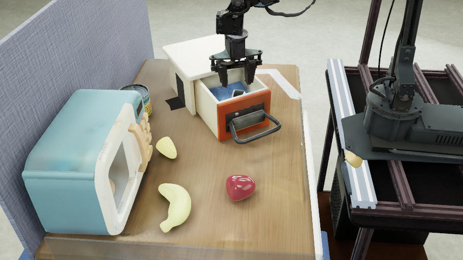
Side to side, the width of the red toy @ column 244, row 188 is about 48 mm.
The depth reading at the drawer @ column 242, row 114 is 756 mm.
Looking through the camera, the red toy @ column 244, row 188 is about 632 mm away.
